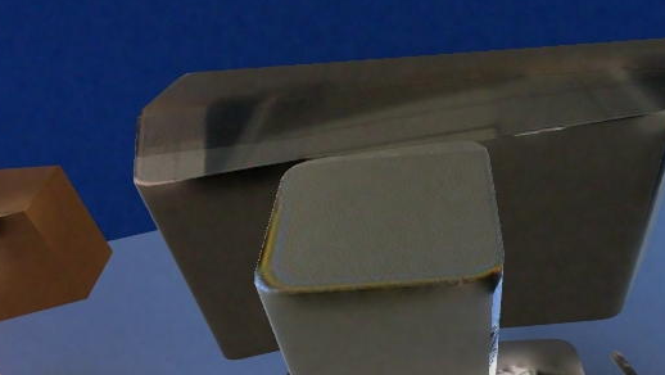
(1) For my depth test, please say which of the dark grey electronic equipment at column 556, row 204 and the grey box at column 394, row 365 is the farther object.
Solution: The dark grey electronic equipment.
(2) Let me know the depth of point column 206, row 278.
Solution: 423 millimetres.
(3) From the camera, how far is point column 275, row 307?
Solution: 282 millimetres.
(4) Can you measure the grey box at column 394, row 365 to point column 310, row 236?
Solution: 91 millimetres.
